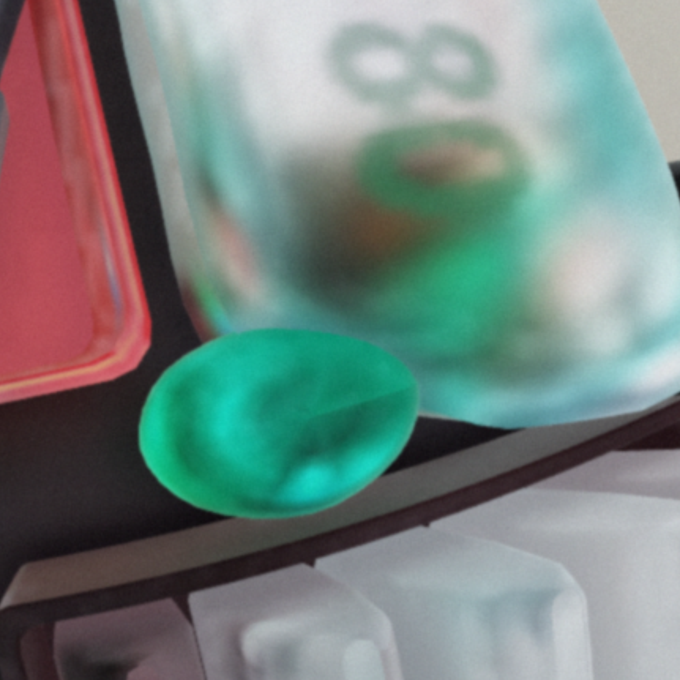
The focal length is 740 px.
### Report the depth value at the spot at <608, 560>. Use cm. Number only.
11.0

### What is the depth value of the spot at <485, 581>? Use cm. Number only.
10.4

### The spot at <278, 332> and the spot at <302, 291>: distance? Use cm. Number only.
0.7

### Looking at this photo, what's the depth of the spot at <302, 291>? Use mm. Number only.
110

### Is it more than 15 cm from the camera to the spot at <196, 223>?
No.

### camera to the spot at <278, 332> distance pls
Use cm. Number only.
11.2

